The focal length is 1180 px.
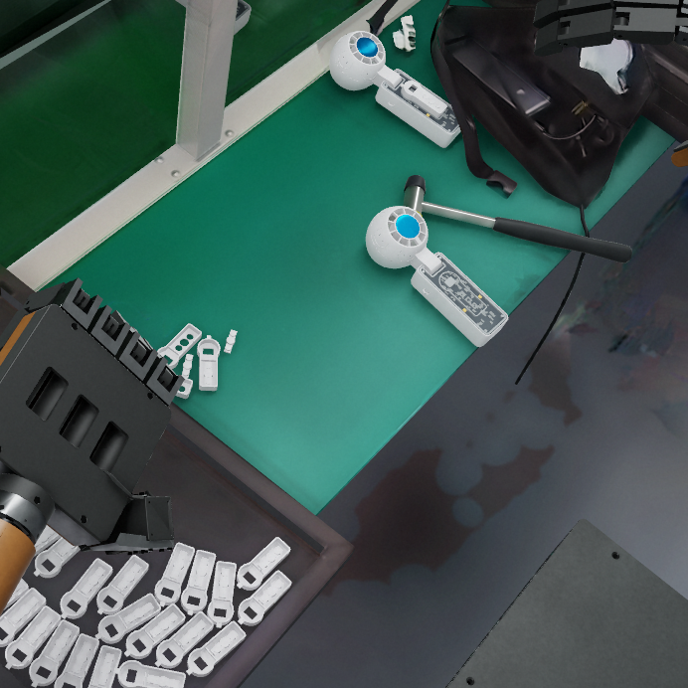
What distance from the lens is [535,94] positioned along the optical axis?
1.330 metres

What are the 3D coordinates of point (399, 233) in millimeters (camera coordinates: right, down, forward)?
(55, -111, 1187)

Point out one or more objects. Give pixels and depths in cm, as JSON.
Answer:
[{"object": "white handheld fan", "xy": [399, 250], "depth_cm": 118.8}, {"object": "black bag", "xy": [585, 94], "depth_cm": 132.9}]

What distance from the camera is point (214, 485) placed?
1060mm

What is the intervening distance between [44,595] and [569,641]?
0.677m

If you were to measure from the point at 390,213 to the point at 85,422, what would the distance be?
0.476 metres

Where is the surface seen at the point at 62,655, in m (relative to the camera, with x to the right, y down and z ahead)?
(-0.229, 0.253, 0.954)

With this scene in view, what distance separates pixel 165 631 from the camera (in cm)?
98.0

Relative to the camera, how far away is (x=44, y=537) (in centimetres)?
100.1

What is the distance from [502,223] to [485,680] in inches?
20.47

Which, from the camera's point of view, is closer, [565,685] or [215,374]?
[215,374]

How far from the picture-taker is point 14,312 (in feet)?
3.661

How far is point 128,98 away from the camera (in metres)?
1.306

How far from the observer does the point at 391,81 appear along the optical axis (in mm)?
1324

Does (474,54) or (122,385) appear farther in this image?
(474,54)

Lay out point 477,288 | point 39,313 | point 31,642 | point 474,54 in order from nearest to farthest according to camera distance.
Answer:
point 39,313
point 31,642
point 477,288
point 474,54

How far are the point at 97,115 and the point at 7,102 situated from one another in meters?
0.098

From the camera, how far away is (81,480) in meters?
0.796
